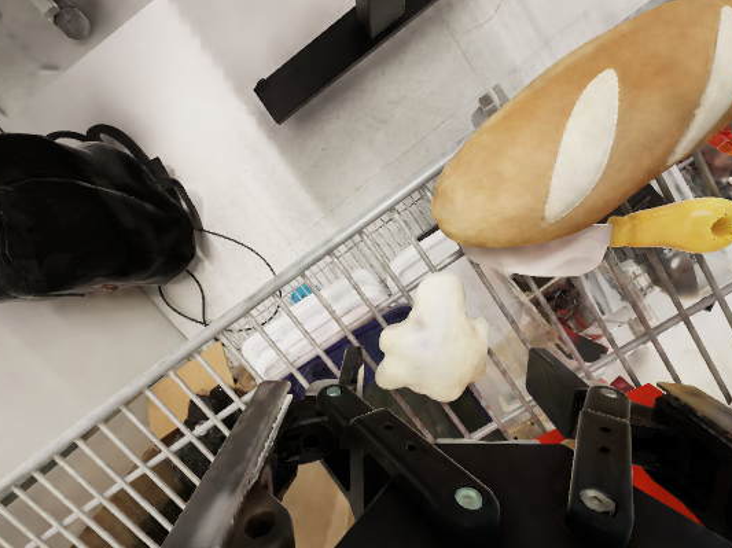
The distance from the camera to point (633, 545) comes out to 0.06 m.
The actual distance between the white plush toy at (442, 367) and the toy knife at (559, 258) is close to 0.08 m.
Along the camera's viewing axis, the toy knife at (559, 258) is 0.18 m out.
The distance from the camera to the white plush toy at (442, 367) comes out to 0.16 m.
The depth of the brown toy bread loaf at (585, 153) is 0.12 m.
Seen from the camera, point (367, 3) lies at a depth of 0.60 m.
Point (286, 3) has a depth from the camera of 0.81 m.
